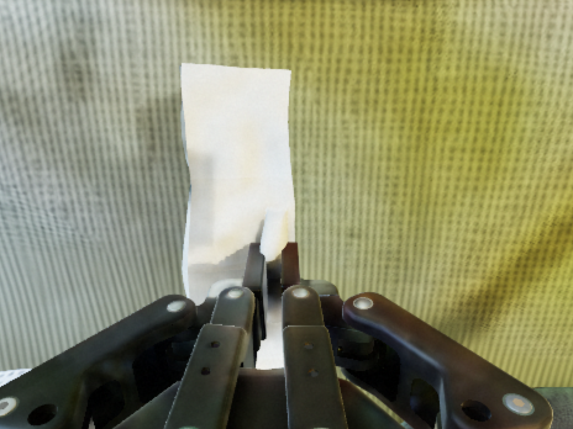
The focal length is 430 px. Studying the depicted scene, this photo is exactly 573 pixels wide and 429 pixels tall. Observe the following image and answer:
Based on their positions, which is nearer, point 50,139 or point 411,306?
point 50,139

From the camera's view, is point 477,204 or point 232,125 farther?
point 477,204

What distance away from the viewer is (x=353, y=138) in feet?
0.951

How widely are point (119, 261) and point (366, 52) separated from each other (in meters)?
0.227

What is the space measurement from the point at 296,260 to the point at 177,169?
163mm

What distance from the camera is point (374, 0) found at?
26.4 centimetres

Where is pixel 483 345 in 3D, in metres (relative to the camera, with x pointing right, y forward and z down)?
(0.165, 0.360, 0.110)

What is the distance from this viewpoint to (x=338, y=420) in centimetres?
8.6

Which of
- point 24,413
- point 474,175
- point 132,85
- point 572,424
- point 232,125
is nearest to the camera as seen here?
point 24,413

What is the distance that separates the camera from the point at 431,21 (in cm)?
26.5

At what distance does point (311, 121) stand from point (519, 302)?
8.74 inches

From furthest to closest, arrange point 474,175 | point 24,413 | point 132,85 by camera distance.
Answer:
point 474,175, point 132,85, point 24,413

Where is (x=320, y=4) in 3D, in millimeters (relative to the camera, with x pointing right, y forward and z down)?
(21, 264, -127)

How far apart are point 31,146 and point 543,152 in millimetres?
344

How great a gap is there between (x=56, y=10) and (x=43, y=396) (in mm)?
247

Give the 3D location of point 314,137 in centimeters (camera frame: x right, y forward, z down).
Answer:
(1.9, 28.9, -5.1)

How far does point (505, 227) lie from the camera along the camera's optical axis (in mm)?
318

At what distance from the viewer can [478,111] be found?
11.13 inches

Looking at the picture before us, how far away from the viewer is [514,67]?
0.898 feet

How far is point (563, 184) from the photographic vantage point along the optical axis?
0.991 feet

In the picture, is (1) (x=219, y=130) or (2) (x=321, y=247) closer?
(1) (x=219, y=130)

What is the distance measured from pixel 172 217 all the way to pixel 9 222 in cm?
11.6

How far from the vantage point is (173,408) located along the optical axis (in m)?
0.089
